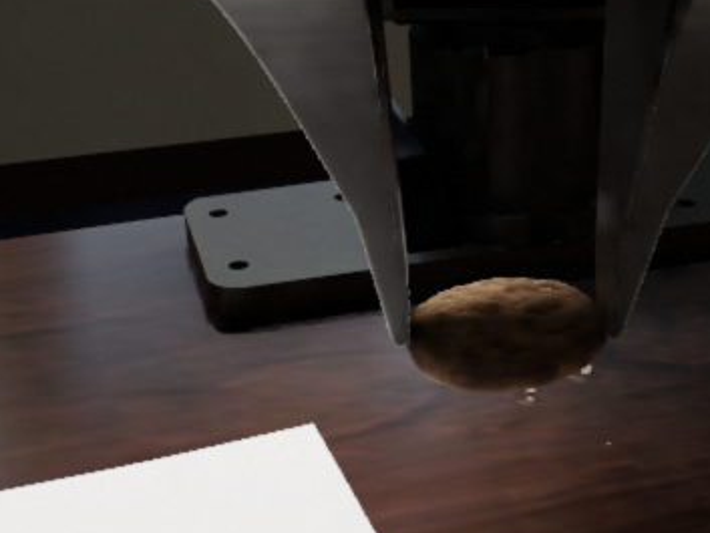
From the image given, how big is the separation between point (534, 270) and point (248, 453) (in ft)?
0.396

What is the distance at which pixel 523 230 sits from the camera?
46.0 cm

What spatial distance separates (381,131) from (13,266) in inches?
11.51

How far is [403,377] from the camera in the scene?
0.425 meters

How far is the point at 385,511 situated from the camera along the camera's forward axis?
368 mm

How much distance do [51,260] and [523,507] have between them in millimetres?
200

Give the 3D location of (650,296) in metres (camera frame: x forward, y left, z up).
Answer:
(0.461, -0.087, -0.009)

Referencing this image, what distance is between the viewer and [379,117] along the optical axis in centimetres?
22.8

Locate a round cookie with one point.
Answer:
(542, 316)

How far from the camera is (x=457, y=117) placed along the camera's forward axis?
0.456m

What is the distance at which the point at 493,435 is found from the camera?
39.6 centimetres

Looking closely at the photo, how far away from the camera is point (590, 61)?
450 millimetres

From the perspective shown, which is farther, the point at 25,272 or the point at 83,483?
the point at 25,272

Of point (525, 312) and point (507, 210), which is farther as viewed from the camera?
point (507, 210)

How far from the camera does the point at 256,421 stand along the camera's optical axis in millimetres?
408

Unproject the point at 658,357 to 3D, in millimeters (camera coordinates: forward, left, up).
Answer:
(428, -83, -25)

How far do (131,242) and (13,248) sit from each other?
0.038 meters
